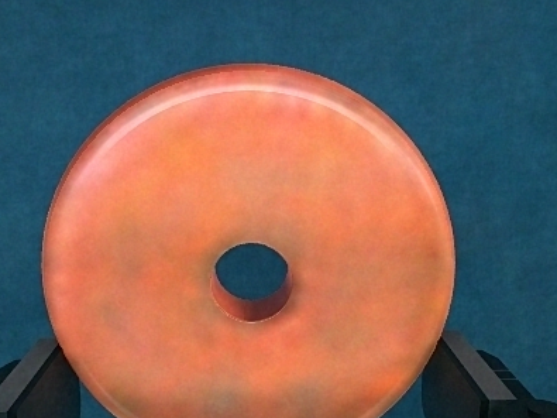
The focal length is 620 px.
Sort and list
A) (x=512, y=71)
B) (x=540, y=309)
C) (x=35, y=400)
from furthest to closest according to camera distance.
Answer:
(x=540, y=309), (x=512, y=71), (x=35, y=400)

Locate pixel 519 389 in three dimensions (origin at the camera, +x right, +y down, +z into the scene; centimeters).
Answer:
(4.8, 3.6, 12.2)

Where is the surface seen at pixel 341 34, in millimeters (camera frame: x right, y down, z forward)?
(24, -65, 235)

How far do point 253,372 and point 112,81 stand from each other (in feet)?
0.46

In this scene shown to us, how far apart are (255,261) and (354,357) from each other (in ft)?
0.40

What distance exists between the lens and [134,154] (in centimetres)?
12.4

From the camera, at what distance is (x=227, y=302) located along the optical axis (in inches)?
5.38

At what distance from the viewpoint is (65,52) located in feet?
0.75

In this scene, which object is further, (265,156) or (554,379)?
(554,379)

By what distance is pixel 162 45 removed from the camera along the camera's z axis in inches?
9.07

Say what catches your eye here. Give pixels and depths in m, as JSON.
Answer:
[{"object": "orange ring toy", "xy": [179, 167], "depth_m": 0.125}]

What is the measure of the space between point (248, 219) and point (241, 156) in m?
0.01

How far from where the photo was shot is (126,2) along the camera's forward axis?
0.23m

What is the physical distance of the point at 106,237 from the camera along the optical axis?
127mm

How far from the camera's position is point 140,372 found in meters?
0.13

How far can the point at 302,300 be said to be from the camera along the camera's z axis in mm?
131

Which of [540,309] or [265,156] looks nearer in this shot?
[265,156]

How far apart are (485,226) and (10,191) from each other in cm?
18.8
